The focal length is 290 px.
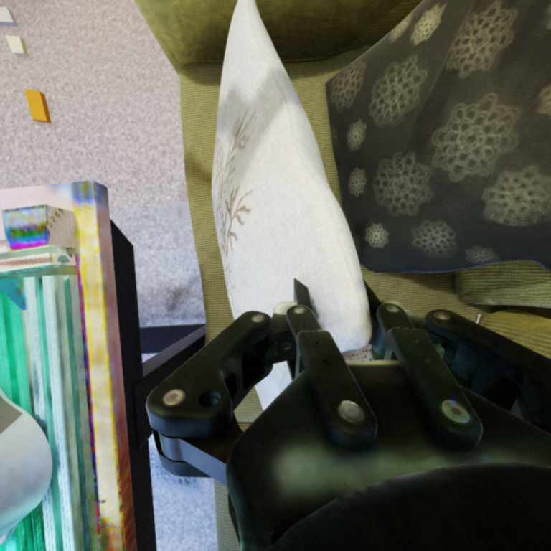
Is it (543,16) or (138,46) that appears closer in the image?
(543,16)

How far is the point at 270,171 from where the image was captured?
0.676ft

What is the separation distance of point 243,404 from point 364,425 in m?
0.64

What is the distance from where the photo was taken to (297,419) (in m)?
0.07

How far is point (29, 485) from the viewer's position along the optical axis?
30.3cm

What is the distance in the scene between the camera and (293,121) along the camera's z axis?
217mm

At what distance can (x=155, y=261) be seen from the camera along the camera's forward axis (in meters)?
1.08

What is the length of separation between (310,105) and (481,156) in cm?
38.8

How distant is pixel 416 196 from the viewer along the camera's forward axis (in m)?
0.46

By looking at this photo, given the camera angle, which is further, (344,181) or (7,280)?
(344,181)

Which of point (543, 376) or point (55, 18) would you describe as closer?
point (543, 376)

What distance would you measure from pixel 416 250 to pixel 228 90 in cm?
39.8

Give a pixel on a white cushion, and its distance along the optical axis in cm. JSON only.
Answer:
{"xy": [267, 138], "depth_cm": 22.3}

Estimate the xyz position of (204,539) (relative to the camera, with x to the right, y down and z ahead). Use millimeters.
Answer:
(-268, 1000, 1082)

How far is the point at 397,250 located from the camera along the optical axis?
21.32 inches

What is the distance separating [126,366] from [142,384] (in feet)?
0.17

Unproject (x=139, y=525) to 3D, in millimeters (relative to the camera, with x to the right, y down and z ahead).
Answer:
(-202, 372, 424)

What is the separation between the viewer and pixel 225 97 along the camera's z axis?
311 mm
